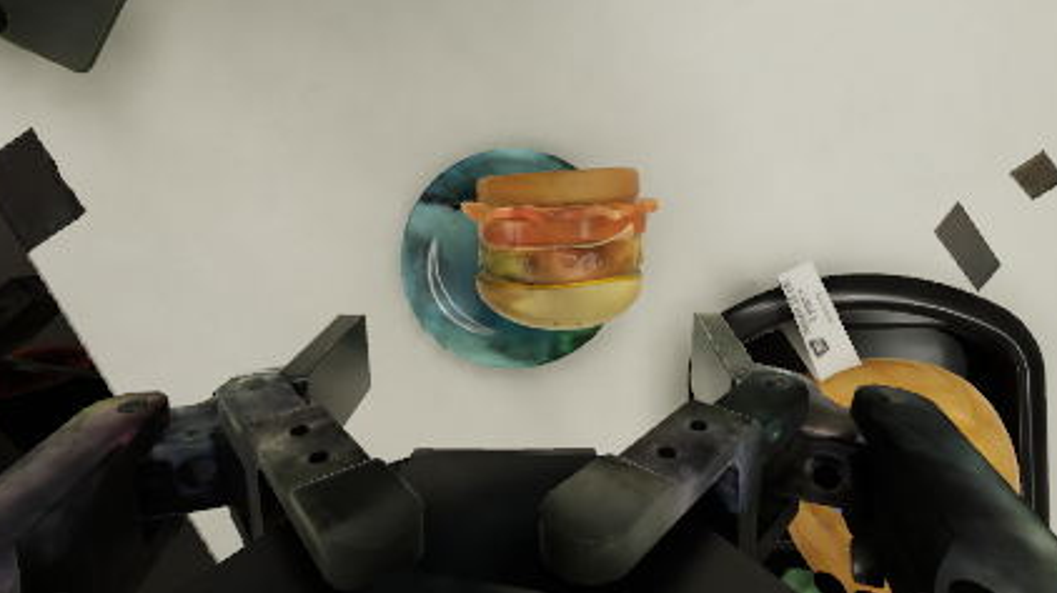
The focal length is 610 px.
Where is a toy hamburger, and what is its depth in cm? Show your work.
Pixel: (557, 228)
Edge pixels: (478, 255), (643, 244)
Size in the image = sqrt((643 - 478)^2 + (255 - 244)^2) = 165 px
True size ≈ 6.4 cm
Depth = focal length * true size / size in the image = 610 * 6.4 / 165 = 23.7 cm
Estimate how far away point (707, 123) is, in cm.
29.3
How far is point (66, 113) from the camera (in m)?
0.293
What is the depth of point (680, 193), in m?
0.292
